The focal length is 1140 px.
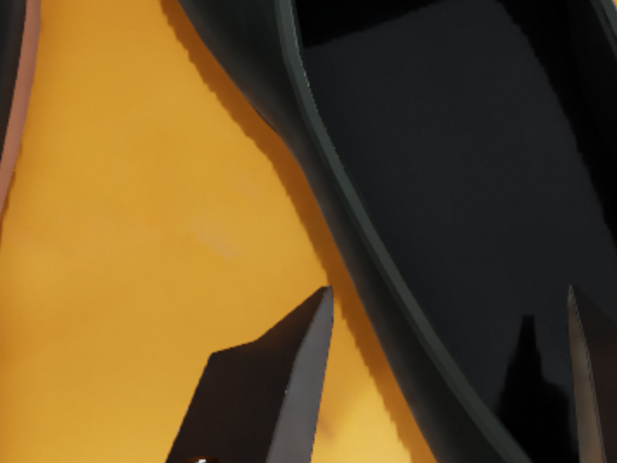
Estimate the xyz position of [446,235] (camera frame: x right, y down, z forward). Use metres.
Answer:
(0.028, 0.001, 0.226)

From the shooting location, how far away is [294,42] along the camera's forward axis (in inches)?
7.86

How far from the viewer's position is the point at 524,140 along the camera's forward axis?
23.1 centimetres

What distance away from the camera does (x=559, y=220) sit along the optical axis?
0.735ft

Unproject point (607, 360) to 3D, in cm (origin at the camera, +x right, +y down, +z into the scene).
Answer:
(4.0, 1.7, 15.0)

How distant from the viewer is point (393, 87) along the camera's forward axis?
9.37 inches

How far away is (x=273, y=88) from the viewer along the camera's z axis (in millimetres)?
207

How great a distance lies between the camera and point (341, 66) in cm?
24.1

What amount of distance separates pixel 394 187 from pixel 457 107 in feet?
0.071

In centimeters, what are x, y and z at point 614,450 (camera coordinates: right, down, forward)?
(3.6, 2.6, 13.2)

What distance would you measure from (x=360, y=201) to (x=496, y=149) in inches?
1.96

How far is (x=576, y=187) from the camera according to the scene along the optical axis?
226 millimetres

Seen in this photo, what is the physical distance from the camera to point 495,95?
9.23 inches

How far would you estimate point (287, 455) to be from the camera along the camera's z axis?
0.491ft

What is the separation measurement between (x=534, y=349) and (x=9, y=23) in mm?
124
